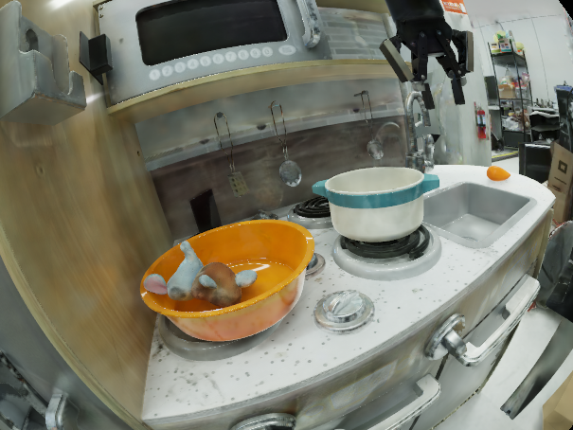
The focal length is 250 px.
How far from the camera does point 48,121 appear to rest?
0.107 m

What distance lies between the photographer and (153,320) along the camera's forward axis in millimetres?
225

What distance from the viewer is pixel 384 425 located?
18.5 cm

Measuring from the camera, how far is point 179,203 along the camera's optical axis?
44.8cm

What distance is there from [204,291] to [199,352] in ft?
0.170

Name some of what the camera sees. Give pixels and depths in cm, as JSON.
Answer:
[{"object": "cream pot", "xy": [389, 206], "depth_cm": 24.3}, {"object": "hanging utensil", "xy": [289, 169], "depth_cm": 43.8}, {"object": "stove knob", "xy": [349, 305], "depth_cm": 19.4}, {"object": "microwave door", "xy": [246, 29], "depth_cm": 27.6}, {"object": "sink", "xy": [479, 223], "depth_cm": 40.0}]

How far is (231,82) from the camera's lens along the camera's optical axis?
307 mm

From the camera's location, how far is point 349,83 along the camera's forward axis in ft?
1.546

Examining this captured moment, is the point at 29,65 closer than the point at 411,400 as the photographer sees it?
Yes

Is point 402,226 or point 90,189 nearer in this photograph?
point 90,189

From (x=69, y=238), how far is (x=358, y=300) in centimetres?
22.4

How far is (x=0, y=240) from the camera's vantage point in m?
0.063

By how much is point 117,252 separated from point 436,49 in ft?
1.413

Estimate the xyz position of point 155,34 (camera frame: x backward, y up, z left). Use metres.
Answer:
(-0.239, 0.239, 0.164)

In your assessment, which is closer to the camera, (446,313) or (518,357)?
(446,313)

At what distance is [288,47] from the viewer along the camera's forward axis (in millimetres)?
293

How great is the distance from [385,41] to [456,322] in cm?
31.8

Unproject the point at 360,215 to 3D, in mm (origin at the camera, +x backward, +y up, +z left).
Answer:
(-257, 0, -77)
